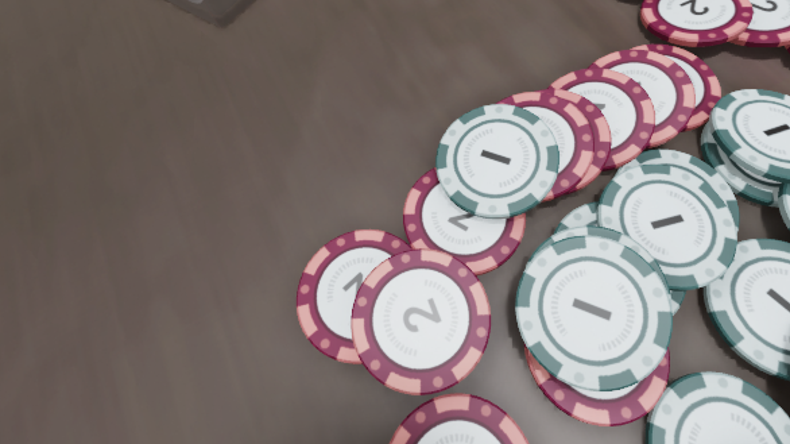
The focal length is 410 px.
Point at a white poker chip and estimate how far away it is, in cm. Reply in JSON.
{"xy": [623, 334], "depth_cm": 10.5}
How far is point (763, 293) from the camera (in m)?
0.116
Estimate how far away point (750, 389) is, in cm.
10.8
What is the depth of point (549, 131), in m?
0.131
